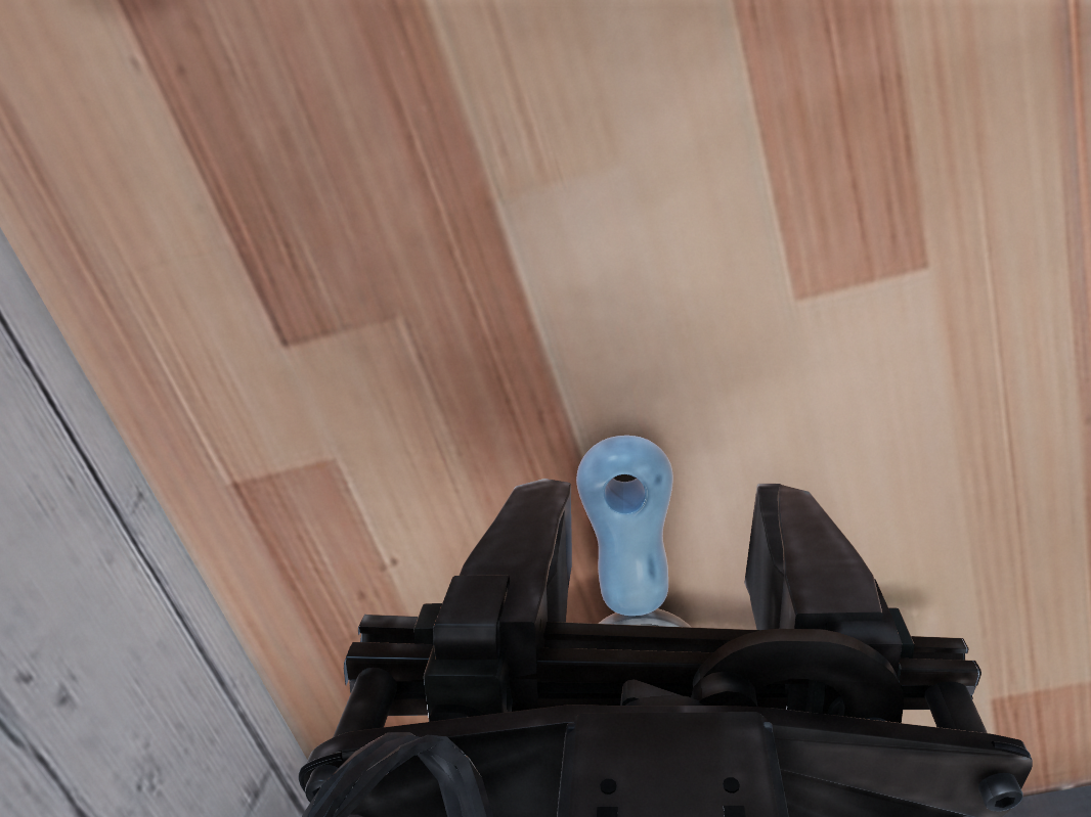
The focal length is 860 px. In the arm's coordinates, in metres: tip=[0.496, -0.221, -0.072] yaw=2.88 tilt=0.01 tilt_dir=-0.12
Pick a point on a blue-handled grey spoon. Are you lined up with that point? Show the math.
Blue-handled grey spoon: at (637, 571)
Spot straight below the gripper: (659, 467)
Error right in the picture ~ -0.006 m
Error up in the picture ~ -0.025 m
Picture right, in the arm's axes = (cos(yaw), sin(yaw)) = (cos(2.88), sin(2.88)) = (-0.966, 0.259)
Picture up, in the arm's axes = (-sin(yaw), cos(yaw)) = (-0.259, -0.966)
Move = error right * picture right + error up * picture up = -0.006 * (-0.966, 0.259) + (-0.025) * (-0.259, -0.966) = (0.012, 0.023) m
New position = tip + move = (0.496, -0.221) + (0.012, 0.023) = (0.508, -0.198) m
Length of the move = sqrt(0.012**2 + 0.023**2) = 0.026 m
Lined up (within 0.02 m)? 0.026 >= 0.02, so no
